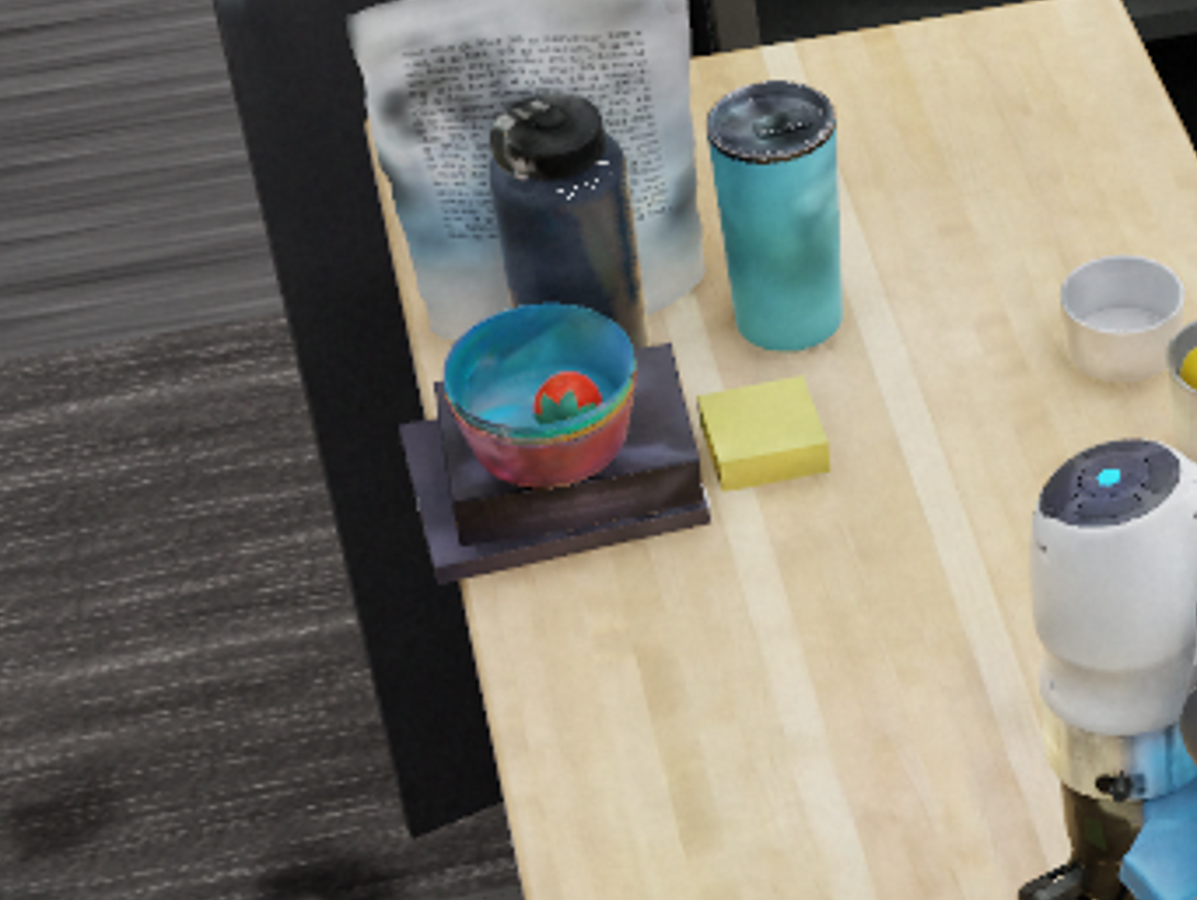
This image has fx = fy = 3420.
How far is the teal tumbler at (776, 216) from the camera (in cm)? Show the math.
Actual span ≈ 19.0 cm
Endpoints: (769, 80), (783, 352)
Apparent span = √((783 − 769)² + (352 − 80)²) = 272 px
Depth = focal length × actual span / apparent span = 3420 × 19.0 / 272 = 238.9 cm
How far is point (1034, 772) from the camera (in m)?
2.12
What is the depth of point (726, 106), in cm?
232.6
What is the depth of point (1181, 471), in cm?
165.6
